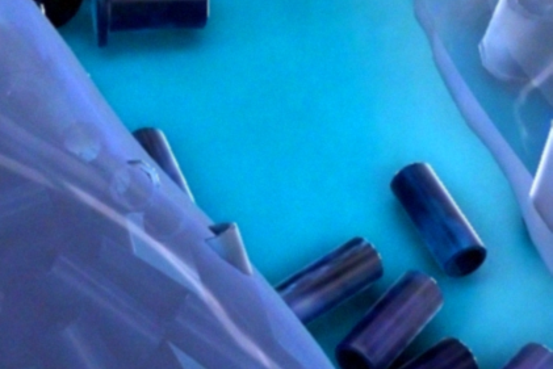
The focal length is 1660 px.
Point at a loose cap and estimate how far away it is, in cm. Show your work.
Position in the image: (185, 0)
Endpoints: (92, 0), (208, 0)
Span in pixels = 208 - 92 = 116 px
Physical span: about 3.4 cm
Distance from the camera = focal length * physical span / span in pixels = 1660 * 3.4 / 116 = 48.7 cm
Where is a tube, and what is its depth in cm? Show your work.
Position in the image: (331, 271)
Endpoints: (318, 258), (345, 301)
Span in pixels = sqrt((345 - 318)^2 + (301 - 258)^2) = 51 px
Physical span: about 1.2 cm
Distance from the camera = focal length * physical span / span in pixels = 1660 * 1.2 / 51 = 39.1 cm
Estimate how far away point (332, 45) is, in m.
0.498
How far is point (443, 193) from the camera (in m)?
0.438
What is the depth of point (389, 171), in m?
0.460
